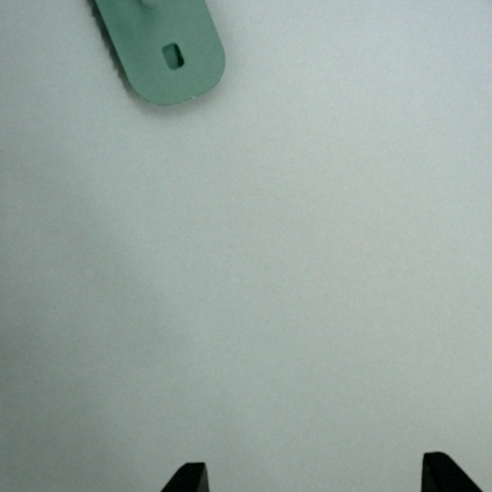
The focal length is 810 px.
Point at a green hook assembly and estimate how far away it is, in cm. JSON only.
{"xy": [136, 13], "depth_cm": 18.3}
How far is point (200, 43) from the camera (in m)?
0.187
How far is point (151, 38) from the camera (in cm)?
18.4
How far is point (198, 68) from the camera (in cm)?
18.7
